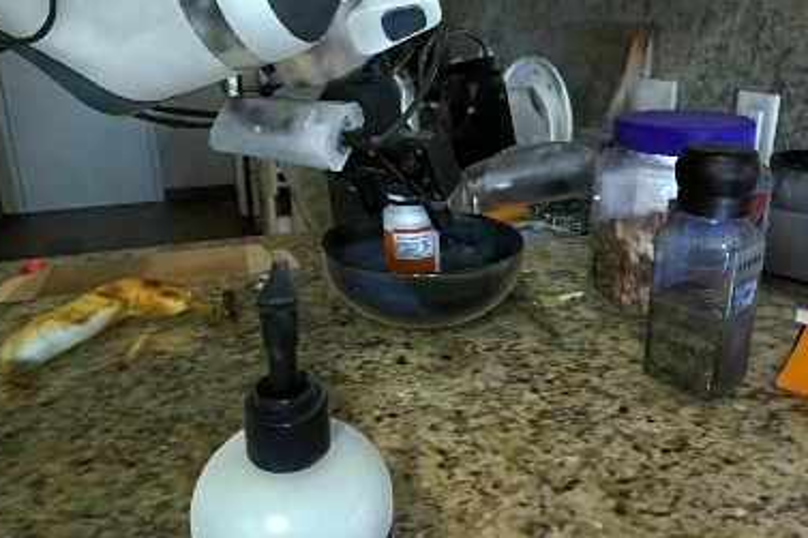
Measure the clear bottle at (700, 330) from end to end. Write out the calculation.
True span ≈ 12.9 cm
Endpoints: (694, 398), (712, 218)
Span in pixels = √((712 - 694)² + (398 - 218)²) = 181 px
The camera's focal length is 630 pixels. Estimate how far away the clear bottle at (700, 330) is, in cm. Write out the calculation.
Depth = focal length · true span / span in pixels = 630 · 12.9 / 181 = 44.9 cm
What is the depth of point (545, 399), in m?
0.452
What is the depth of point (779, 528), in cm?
33.4
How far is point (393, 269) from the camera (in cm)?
58.4
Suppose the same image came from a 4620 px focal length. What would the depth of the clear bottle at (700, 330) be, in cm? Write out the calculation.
Depth = focal length · true span / span in pixels = 4620 · 12.9 / 181 = 329.3 cm
